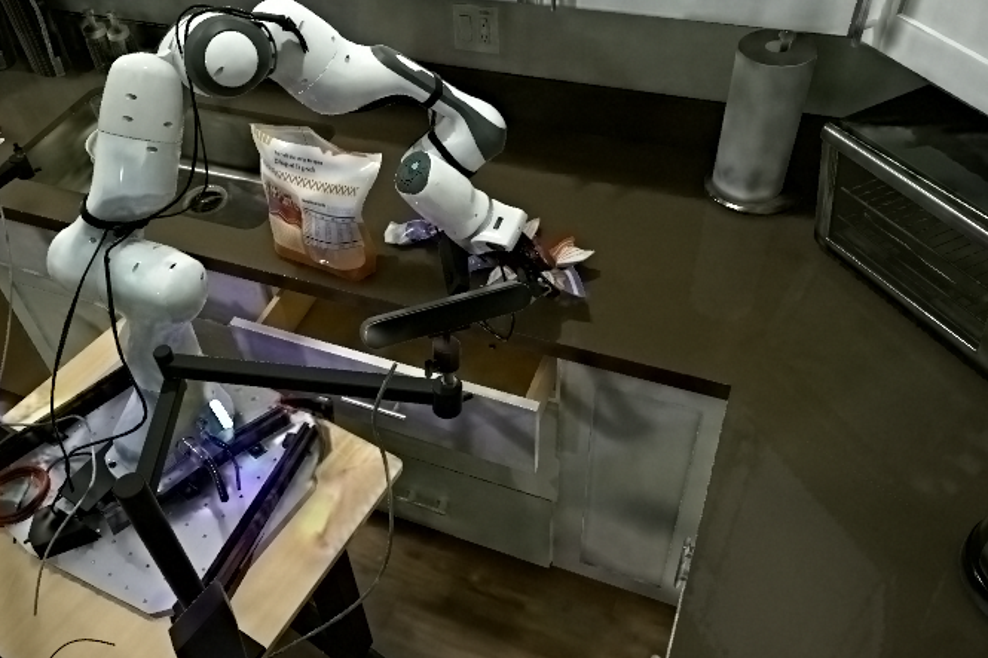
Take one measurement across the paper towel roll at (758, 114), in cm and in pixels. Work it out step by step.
Actual size: about 12.7 cm
Edge pixels: (725, 108), (798, 123)
Apparent size = sqrt((798 - 725)^2 + (123 - 108)^2) = 75 px
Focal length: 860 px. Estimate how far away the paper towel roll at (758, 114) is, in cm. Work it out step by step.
Depth = focal length * actual size / apparent size = 860 * 12.7 / 75 = 145.6 cm
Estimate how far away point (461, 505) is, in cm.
200.3
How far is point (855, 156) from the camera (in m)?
1.31
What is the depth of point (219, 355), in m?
2.00
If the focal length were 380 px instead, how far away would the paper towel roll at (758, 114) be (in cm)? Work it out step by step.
Depth = focal length * actual size / apparent size = 380 * 12.7 / 75 = 64.3 cm
